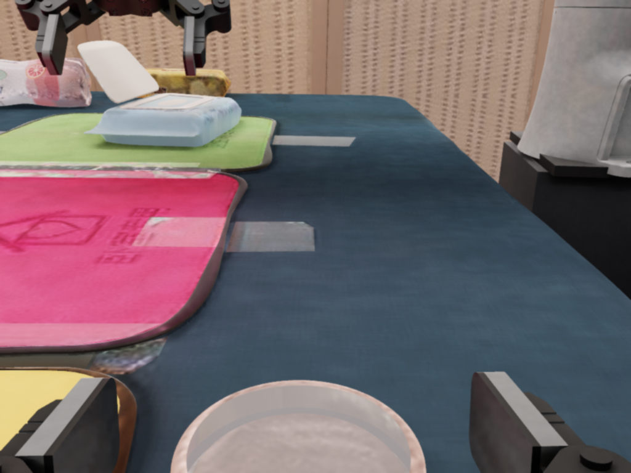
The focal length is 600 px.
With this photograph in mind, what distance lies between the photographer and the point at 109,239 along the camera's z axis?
36.4 centimetres

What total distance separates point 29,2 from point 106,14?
97.5 centimetres

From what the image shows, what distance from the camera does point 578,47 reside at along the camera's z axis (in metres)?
0.550

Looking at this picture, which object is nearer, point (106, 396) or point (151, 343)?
point (106, 396)

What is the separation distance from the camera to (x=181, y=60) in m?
1.316

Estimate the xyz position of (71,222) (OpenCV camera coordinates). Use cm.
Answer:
(-15.9, -0.9, 39.1)

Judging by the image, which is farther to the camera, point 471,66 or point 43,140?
point 471,66

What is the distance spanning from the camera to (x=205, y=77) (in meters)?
0.948

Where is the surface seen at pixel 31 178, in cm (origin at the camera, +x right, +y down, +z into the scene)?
(-23.1, -4.7, 48.8)

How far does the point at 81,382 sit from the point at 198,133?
1.609 feet

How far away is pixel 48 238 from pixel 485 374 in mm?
302

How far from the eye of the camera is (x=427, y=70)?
130.1 cm

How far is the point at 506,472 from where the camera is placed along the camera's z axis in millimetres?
122

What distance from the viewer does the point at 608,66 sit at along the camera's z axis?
53.5 cm

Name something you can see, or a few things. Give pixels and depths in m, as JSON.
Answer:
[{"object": "green cloth", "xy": [29, 149], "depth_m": 0.589}, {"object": "light blue wipes pack", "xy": [193, 127], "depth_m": 0.603}]

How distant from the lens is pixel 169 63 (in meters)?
1.322

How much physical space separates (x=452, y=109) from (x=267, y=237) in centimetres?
105.4

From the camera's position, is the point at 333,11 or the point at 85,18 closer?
the point at 85,18
